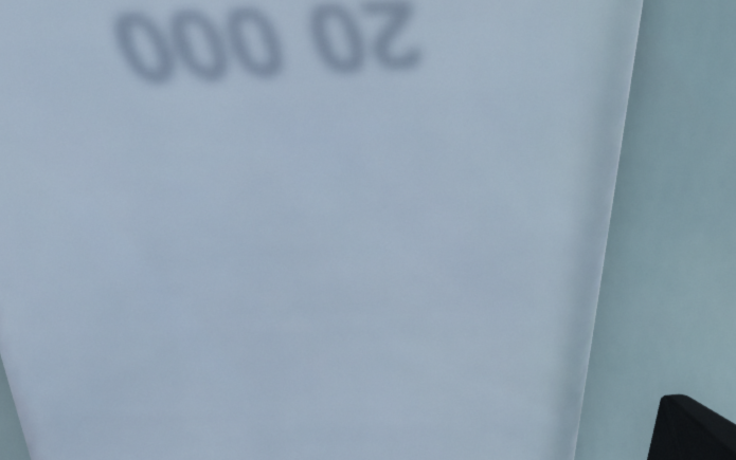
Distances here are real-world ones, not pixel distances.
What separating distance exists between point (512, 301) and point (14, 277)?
54 mm

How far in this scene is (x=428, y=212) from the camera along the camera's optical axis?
0.288ft

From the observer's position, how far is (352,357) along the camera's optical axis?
0.097m

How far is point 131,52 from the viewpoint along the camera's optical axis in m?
0.078

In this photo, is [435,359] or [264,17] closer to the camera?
[264,17]

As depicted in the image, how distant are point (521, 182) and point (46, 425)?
62 millimetres

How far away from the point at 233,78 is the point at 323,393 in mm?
40

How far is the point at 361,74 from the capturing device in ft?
0.262

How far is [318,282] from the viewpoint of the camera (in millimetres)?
92

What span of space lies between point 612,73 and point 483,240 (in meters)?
0.021

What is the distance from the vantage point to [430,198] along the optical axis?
87mm

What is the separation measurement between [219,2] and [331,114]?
0.015 metres

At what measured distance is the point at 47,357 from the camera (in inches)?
3.74

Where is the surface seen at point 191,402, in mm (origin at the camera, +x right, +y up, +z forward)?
(-21, -20, 99)

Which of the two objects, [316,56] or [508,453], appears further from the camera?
[508,453]

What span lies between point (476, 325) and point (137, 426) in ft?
0.138

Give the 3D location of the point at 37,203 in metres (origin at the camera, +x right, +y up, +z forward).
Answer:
(-0.034, 0.003, 0.085)

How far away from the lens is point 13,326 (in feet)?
0.304

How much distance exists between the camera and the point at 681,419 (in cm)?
10.5

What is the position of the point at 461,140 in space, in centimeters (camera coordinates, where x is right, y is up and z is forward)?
(0.9, 0.9, 8.4)
